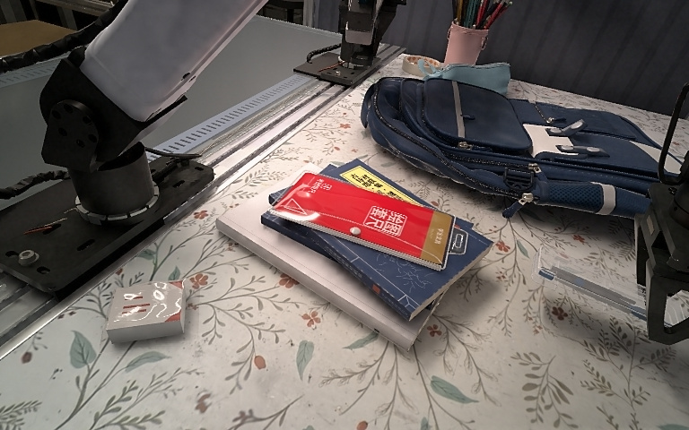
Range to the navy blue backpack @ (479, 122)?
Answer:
About 54.3 cm from the camera.
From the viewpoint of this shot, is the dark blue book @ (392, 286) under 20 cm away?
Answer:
Nope.
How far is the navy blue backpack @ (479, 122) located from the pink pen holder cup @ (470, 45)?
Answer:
Looks like 39.0 cm.
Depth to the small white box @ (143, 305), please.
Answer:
The camera is 27.6 cm from the small white box @ (143, 305).
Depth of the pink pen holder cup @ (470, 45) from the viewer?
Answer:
I'd say 83.5 cm.
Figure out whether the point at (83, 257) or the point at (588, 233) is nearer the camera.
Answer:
The point at (83, 257).
